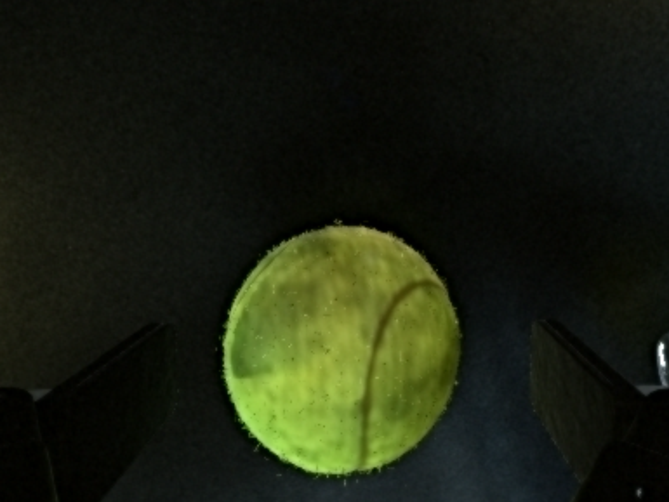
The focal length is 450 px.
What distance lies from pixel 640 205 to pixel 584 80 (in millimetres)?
50

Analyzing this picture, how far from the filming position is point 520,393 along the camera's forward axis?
0.181m

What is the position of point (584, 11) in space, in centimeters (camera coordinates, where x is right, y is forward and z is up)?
(8.1, 12.7, 7.8)

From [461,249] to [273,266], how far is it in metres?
0.074

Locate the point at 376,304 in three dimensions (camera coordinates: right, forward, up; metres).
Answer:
(0.011, 0.109, -0.012)

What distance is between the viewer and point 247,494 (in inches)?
8.27

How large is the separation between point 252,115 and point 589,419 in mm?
127

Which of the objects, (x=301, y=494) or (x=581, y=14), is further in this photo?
(x=301, y=494)

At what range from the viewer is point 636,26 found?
5.00 inches

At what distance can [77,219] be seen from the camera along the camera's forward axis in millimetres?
170

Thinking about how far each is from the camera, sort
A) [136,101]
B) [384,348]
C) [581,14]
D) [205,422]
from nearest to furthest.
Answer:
[384,348] → [581,14] → [136,101] → [205,422]

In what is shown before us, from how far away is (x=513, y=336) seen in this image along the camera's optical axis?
172 mm

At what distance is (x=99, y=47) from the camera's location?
147 millimetres

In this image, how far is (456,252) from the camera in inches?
6.36

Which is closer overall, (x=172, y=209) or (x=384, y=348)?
(x=384, y=348)

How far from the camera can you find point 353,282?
0.111 m

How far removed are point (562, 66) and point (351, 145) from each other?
75mm
